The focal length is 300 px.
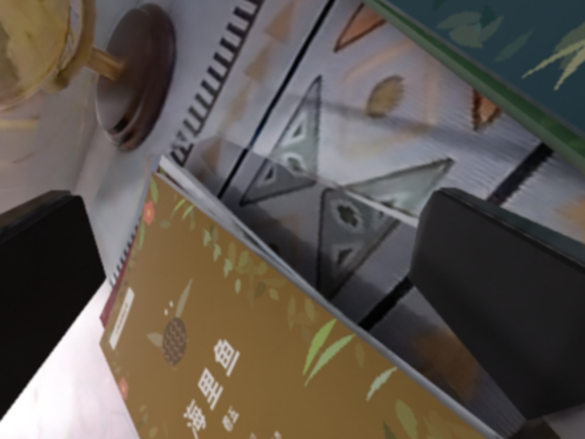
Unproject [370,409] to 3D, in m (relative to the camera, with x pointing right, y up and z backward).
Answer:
(0.025, -0.065, -0.096)

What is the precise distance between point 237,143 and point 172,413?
0.181m

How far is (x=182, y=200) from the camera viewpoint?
182mm

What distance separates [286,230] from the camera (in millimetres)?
174

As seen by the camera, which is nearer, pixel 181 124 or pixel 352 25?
pixel 352 25

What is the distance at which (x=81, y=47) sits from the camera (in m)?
0.273

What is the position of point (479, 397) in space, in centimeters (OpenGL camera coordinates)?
(6.7, -6.6, -10.8)

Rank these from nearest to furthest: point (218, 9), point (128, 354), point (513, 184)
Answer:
1. point (513, 184)
2. point (128, 354)
3. point (218, 9)

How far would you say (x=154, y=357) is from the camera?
18.0cm

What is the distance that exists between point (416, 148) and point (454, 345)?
0.082 m

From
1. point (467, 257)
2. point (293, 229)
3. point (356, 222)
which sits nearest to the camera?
point (467, 257)

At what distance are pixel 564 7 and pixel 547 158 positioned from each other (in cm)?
4.3

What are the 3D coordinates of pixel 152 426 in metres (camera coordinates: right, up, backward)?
(-0.092, -0.135, -0.168)

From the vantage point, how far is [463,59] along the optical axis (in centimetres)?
12.6

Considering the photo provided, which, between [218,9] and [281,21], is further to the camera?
[218,9]

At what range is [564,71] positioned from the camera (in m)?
0.104

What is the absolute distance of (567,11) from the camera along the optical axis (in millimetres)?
107

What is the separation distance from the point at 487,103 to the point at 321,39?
0.099 meters

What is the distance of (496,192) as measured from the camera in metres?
0.120

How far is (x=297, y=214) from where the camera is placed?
6.76 inches

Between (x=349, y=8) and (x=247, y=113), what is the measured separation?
0.259 ft

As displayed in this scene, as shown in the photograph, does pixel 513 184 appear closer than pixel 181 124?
Yes

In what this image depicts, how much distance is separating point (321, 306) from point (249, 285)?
0.133ft
